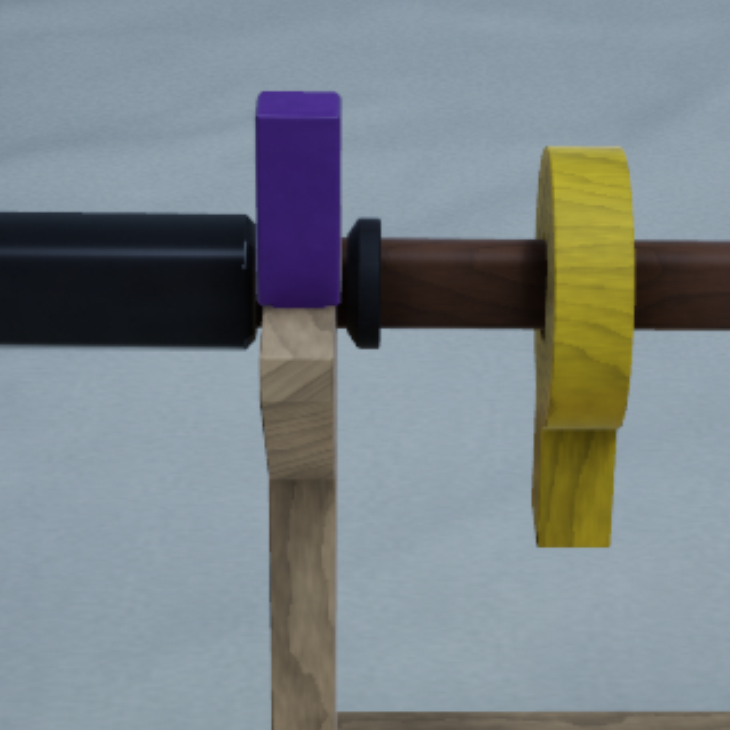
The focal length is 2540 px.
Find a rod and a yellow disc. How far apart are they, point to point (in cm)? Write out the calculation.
Rod: at (14, 295), depth: about 45.1 cm
Yellow disc: at (587, 229), depth: about 44.2 cm
Gap in the image plane: about 10.2 cm
Depth gap = 45.1 - 44.2 = 0.9 cm
Total distance = sqrt(gap in the image plane^2 + depth gap^2) = sqrt(10.2^2 + 0.9^2) = 10.2 cm
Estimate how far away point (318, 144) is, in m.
0.414
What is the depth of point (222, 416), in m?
0.777
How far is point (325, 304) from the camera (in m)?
0.426
